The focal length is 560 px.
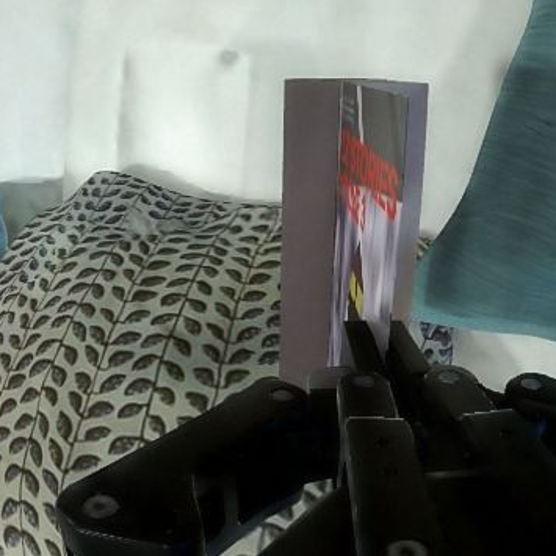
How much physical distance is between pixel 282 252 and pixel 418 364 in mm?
129

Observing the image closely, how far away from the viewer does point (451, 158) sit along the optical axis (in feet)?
1.64

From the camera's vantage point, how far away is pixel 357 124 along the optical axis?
0.18 meters

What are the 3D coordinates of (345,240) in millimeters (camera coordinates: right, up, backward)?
(26, 14, -211)

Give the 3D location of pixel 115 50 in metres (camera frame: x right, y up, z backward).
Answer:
(-0.199, 0.270, -0.614)

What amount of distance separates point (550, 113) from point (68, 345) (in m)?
0.38

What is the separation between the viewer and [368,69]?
1.631ft

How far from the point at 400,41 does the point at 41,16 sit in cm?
49.0

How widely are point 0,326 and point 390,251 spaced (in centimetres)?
40.3

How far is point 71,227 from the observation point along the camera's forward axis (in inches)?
20.87

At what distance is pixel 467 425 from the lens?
96 millimetres

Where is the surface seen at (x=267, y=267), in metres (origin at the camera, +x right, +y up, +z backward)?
(-0.009, 0.009, -0.473)

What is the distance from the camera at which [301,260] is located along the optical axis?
0.25 metres

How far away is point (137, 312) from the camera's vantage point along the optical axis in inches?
16.47

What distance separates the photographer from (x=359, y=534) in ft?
0.23

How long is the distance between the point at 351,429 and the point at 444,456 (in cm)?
2.6

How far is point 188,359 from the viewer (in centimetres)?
39.1
